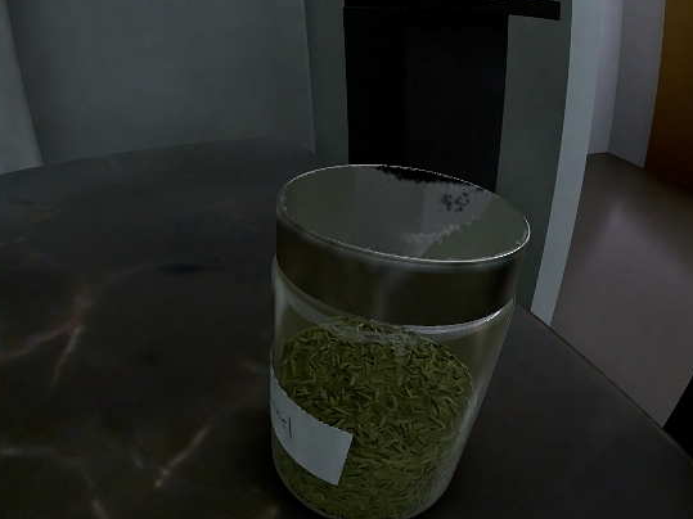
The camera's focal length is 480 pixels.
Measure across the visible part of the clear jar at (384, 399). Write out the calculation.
Real size ≈ 7.0 cm
Edges: (270, 381), (476, 415)
Apparent size = sqrt((476 - 270)^2 + (415 - 381)^2) = 209 px
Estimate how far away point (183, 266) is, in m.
0.34
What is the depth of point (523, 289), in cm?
111.6
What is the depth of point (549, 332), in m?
0.29
